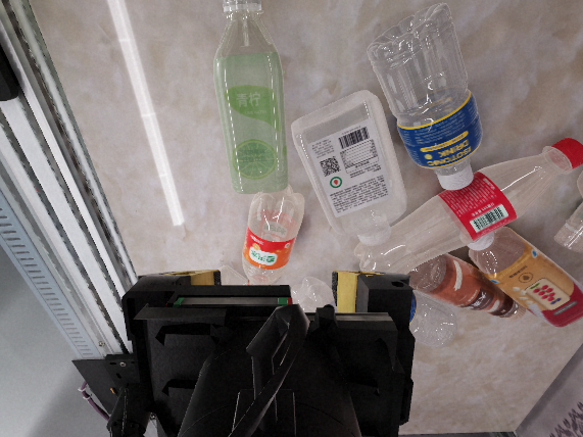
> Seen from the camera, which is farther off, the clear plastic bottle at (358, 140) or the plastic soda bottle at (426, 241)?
the plastic soda bottle
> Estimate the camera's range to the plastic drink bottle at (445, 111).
24.4 centimeters
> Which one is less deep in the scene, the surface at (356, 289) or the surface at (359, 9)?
the surface at (356, 289)
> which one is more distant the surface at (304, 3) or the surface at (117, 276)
the surface at (117, 276)
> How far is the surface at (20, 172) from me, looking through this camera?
32.0 centimeters
